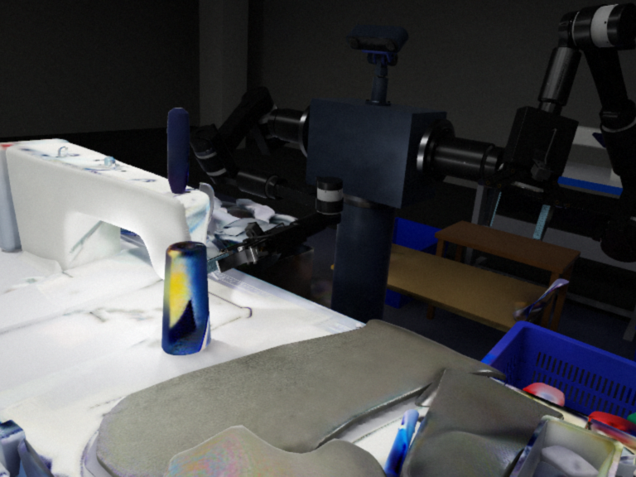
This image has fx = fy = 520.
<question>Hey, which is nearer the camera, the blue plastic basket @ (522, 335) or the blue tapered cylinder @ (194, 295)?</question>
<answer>the blue tapered cylinder</answer>
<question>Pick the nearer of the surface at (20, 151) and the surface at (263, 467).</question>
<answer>The nearer one is the surface at (263, 467).</answer>
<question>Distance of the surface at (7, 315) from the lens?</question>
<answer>The depth is 90.1 cm.</answer>
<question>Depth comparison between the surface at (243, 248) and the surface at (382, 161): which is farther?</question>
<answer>I think the surface at (382, 161).</answer>
